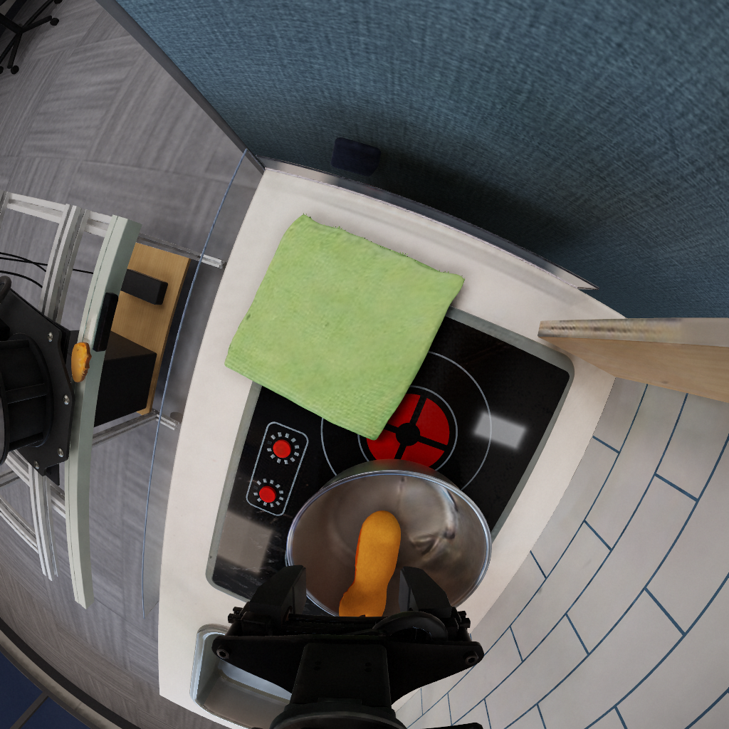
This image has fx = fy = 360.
The green cloth at (361, 348) less wide than 20 centimeters?
A: No B: Yes
Answer: B
Need depth of the orange toy at (378, 539) from the camera.
A: 19.9 centimeters B: 12.3 centimeters C: 7.6 centimeters D: 32.2 centimeters
Answer: A
What is the direct line distance between the green cloth at (361, 348) and the orange toy at (378, 539)?
A: 11.6 centimeters B: 23.9 centimeters C: 16.7 centimeters D: 34.2 centimeters
Answer: A
